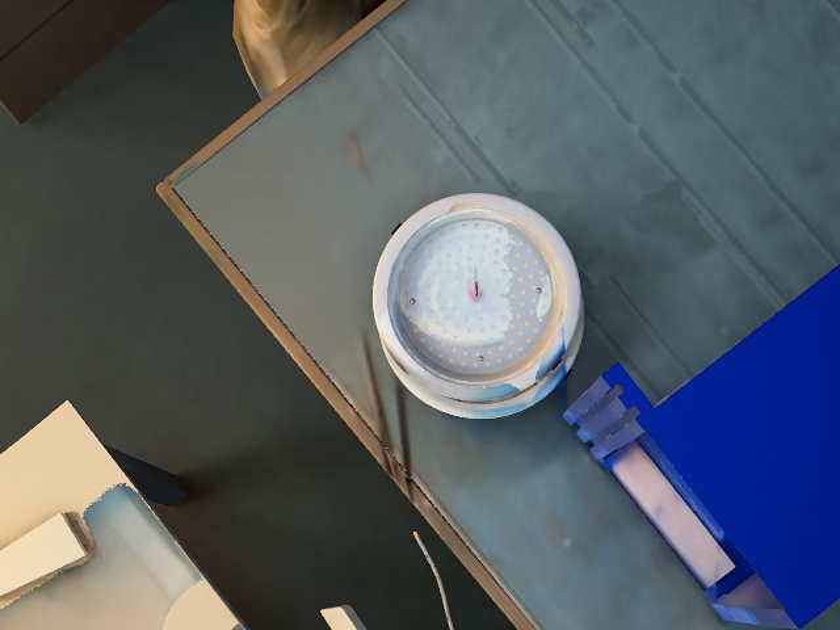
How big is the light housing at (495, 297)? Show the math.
Actual size ~ 17.9 cm
Opposite edges: (372, 297), (581, 297)
Size in the image = 581 - 372 = 209 px
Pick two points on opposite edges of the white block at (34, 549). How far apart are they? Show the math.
Actual size ~ 4.0 cm
Opposite edges: (27, 532), (47, 575)
Size in the image = sqrt((47 - 27)**2 + (575 - 532)**2) = 47 px
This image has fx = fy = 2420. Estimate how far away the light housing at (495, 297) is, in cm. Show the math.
Depth = focal length * actual size / size in the image = 2420 * 17.9 / 209 = 207.3 cm
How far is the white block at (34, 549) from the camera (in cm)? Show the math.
Depth = focal length * actual size / size in the image = 2420 * 4.0 / 47 = 206.0 cm
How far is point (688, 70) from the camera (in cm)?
215.3
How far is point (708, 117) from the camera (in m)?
2.148
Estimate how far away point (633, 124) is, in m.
2.148
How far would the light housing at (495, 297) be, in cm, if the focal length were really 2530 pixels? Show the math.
Depth = focal length * actual size / size in the image = 2530 * 17.9 / 209 = 216.7 cm
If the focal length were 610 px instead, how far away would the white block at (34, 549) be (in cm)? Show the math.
Depth = focal length * actual size / size in the image = 610 * 4.0 / 47 = 51.9 cm
